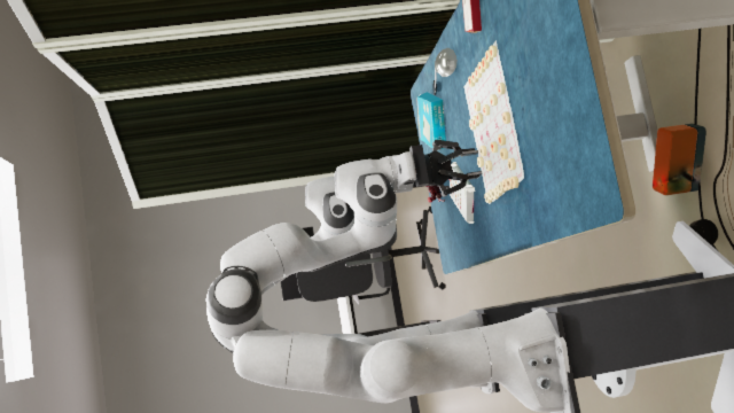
<question>Say how far the blue box at (427, 108) is from pixel (320, 84).
(1) 0.32m
(2) 0.20m
(3) 0.50m
(4) 0.13m</question>
<answer>3</answer>
<question>Say how far the silver ladle at (446, 63) is from the orange box at (689, 143).
(1) 2.09m
(2) 0.79m
(3) 3.40m
(4) 1.29m</question>
<answer>2</answer>
<question>Say how far pixel (159, 122) is from the red box at (468, 8).
(1) 0.28m
(2) 0.59m
(3) 1.21m</question>
<answer>3</answer>
